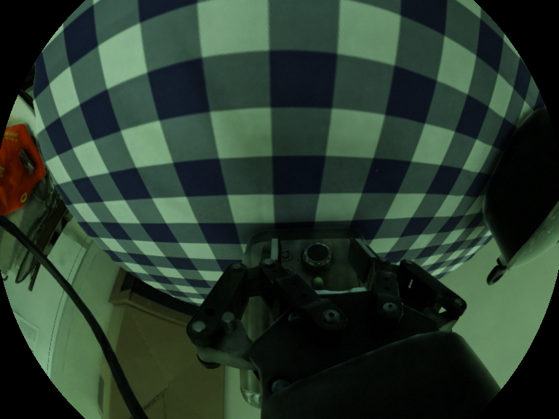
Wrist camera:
<question>What's the straight distance from pixel x=271, y=341 over to the black cooking pot at x=501, y=196? Tell me briefly.</question>
<answer>Roughly 11.5 in.</answer>
<question>Which is farther from the spot the photo was taken from, the black cooking pot at x=501, y=196 or pixel x=238, y=358? Tell me briefly.</question>
<answer>The black cooking pot at x=501, y=196, by depth.</answer>
<question>Which sits closer to the camera, pixel x=443, y=176 or pixel x=373, y=62, in this frame? Tell me briefly.</question>
<answer>The nearer one is pixel x=373, y=62.</answer>
<question>Let me know the depth of pixel x=174, y=294. Tell me briefly.</question>
<answer>Around 15.8 in.</answer>
